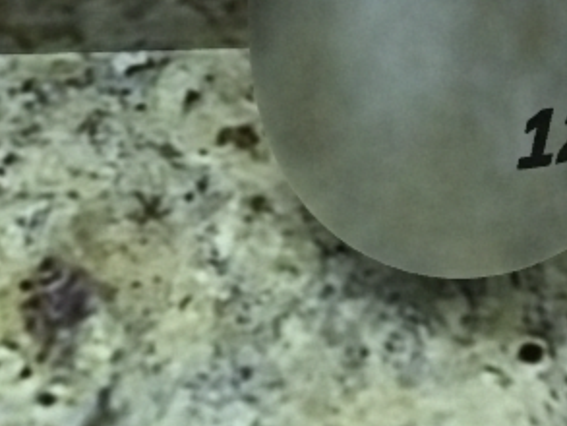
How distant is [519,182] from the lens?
0.570 feet

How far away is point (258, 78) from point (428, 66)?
0.048 metres

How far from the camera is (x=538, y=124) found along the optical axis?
0.163 meters

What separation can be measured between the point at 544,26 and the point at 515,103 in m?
0.015

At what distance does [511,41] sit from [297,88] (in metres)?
0.043

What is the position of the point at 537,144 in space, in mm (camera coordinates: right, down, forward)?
(42, -11, 167)

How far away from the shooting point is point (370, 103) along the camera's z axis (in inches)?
6.59

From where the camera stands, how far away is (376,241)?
0.648 feet

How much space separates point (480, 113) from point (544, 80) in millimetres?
11

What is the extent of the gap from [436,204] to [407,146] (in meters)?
0.015

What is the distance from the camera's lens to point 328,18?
0.161m

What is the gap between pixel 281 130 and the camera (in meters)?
0.194

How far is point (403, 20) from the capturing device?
0.499 ft

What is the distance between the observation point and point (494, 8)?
0.146 m

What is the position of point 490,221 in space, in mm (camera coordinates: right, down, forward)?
(38, 2, 182)

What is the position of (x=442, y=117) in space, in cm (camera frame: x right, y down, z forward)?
(2.6, -1.5, 16.3)

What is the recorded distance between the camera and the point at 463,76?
15.6cm
